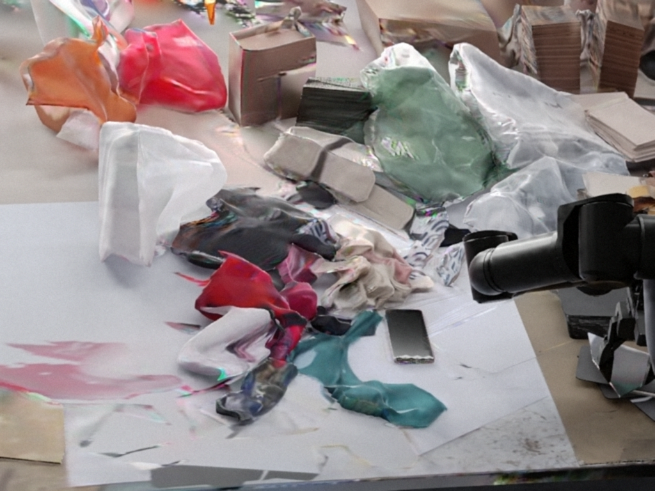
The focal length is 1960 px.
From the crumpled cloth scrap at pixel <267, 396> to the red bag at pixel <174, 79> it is 3.6 ft.
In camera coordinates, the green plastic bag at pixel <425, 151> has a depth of 13.8 ft.
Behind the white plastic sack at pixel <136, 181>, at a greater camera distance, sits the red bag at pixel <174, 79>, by 2.3 ft.
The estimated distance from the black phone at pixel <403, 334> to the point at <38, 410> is 2.4 ft.
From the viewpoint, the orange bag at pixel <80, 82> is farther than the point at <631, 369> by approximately 1.9 ft.
